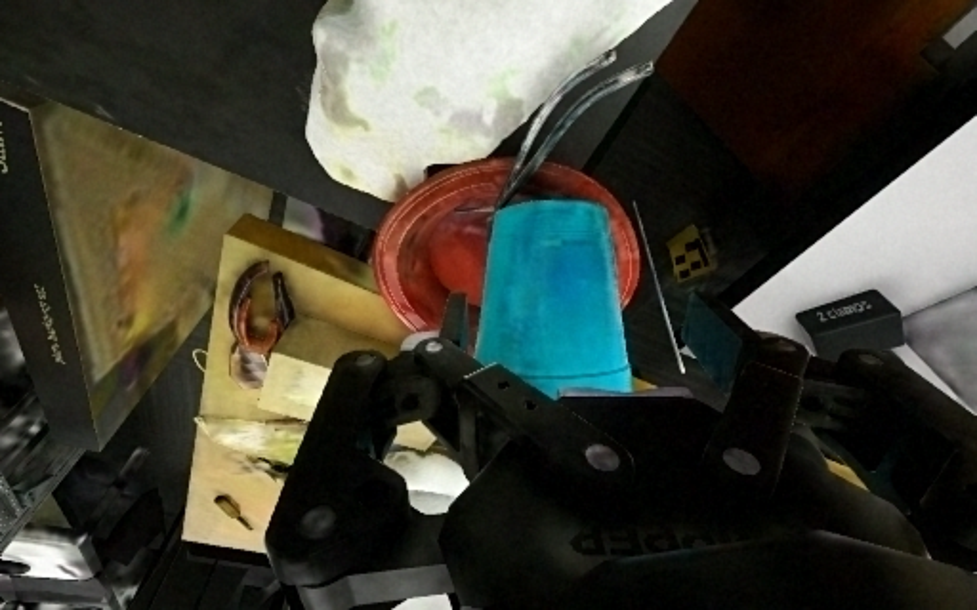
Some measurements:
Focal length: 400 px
- How far forward until the jaws are level with point (277,121)?
1. 55.6 centimeters
2. 5.6 centimeters
3. 25.9 centimeters
4. 12.1 centimeters
- 4
- Say whether point (277,121) is left of the gripper.
1. No
2. Yes
- 2
- Gripper-to-point (483,149) alignment offset, please.
1. 3.8 centimeters right, 5.2 centimeters down
2. 3.8 centimeters left, 5.2 centimeters down
3. 3.8 centimeters left, 5.2 centimeters up
4. 3.8 centimeters right, 5.2 centimeters up
- 3
- Determine if the end effector, advanced 4 centimeters along its pointing direction, would still be short of point (483,149).
1. No
2. Yes
- 2
